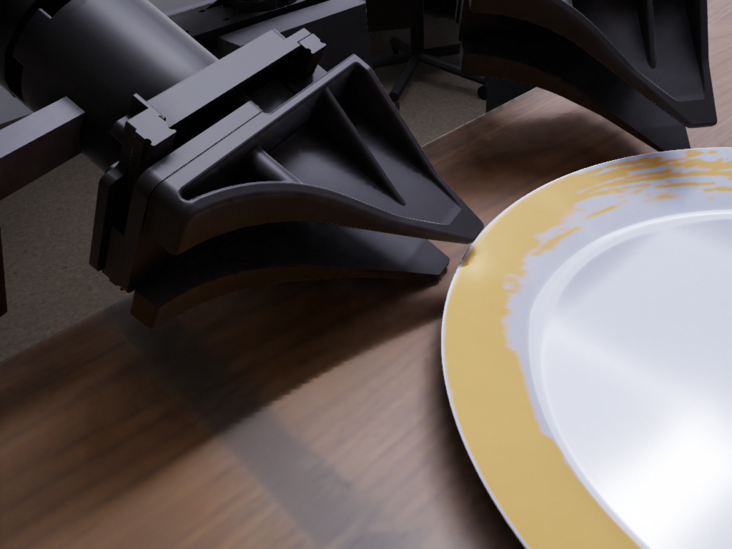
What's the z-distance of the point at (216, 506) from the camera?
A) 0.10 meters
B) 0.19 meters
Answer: B)
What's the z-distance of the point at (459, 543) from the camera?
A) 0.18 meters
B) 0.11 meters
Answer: A)
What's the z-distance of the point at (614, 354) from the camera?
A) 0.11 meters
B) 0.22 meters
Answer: B)
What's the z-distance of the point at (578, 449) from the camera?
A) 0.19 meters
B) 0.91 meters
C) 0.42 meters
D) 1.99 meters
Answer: A)
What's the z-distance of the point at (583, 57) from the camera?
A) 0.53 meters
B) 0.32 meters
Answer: B)
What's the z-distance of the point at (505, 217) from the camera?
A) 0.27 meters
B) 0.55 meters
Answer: A)
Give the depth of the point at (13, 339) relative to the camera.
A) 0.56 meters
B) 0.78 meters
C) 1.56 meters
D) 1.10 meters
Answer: C)
